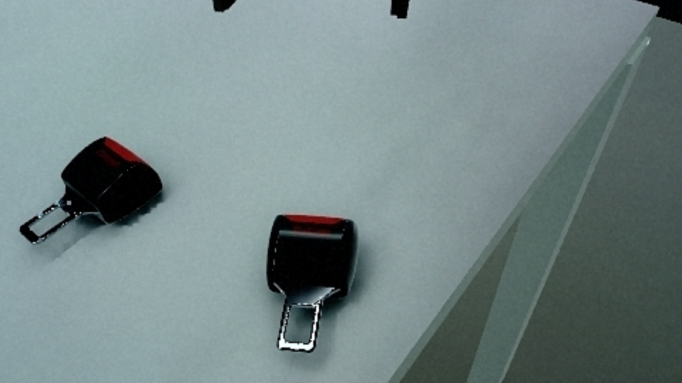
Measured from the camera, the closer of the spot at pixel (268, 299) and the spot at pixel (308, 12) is the spot at pixel (268, 299).
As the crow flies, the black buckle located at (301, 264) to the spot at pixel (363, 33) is 271 mm.
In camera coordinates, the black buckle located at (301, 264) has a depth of 335 mm.
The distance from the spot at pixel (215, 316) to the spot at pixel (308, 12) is 324 mm.
